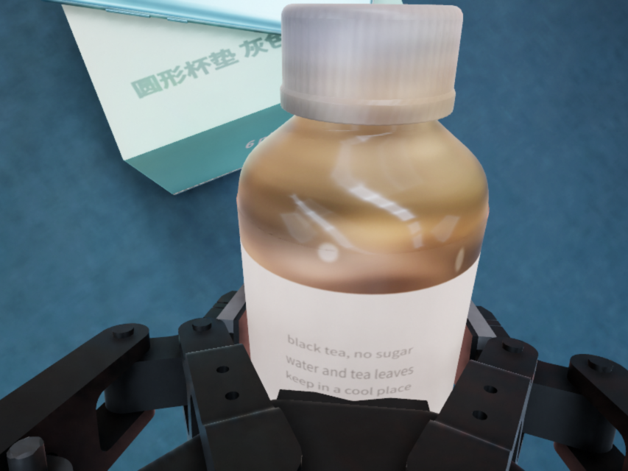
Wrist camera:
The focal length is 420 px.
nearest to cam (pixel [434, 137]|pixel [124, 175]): Pixel [434, 137]
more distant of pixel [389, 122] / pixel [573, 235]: Pixel [573, 235]
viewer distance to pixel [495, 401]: 75 mm
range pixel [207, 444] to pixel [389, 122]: 66 mm
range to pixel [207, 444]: 62 mm
